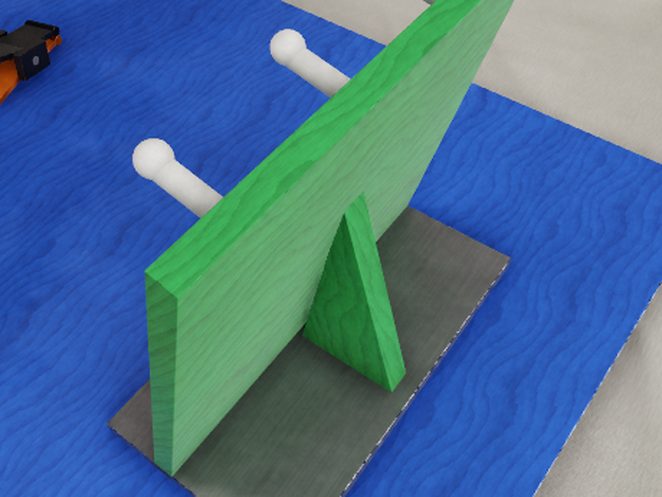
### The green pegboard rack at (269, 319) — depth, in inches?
Around 11 inches

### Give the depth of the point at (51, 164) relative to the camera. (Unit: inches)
Around 17 inches

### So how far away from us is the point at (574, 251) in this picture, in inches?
Around 15 inches

